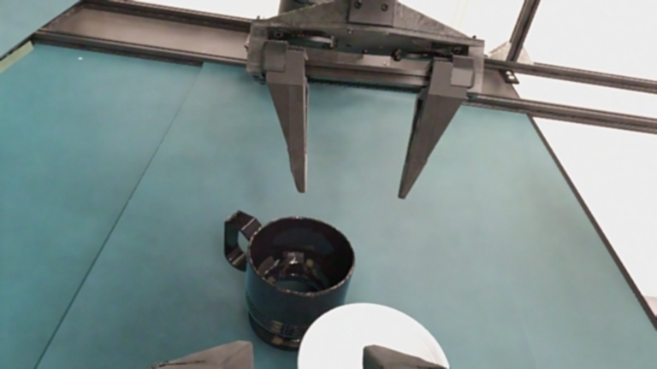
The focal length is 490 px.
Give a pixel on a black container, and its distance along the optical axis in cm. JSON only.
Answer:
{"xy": [307, 247], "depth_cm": 37.4}

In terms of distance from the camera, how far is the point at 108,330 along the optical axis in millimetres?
335

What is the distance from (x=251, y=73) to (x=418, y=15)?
0.361ft

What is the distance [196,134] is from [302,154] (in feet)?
0.851

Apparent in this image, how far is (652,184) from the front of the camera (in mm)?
1220

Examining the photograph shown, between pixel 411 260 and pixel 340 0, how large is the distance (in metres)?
0.236

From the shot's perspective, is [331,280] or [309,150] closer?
[331,280]

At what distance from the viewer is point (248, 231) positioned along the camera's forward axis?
339 millimetres

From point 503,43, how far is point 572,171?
20.88 inches

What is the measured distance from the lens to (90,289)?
1.178 ft

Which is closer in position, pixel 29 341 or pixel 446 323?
pixel 29 341

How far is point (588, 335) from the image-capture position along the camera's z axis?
393 millimetres

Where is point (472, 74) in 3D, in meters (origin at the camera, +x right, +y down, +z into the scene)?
(0.089, -0.068, 0.299)

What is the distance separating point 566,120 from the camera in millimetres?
711

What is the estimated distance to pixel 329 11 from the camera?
29.7 centimetres

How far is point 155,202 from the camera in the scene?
445 millimetres

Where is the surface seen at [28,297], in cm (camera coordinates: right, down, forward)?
(-21.5, 8.1, 34.8)

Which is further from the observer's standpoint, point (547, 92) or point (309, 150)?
point (547, 92)
